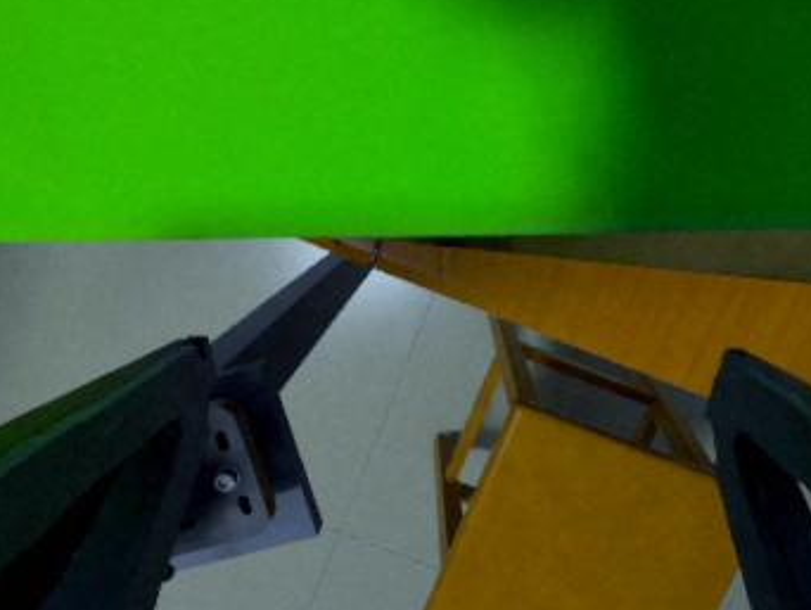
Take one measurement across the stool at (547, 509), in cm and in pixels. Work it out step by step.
Physical span ≈ 47.9 cm
Edge pixels: (433, 466), (732, 581)
Span in the image = √((732 − 433)² + (581 − 466)²) = 320 px
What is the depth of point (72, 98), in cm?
7.6
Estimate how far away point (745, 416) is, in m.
0.085
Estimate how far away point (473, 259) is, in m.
0.298
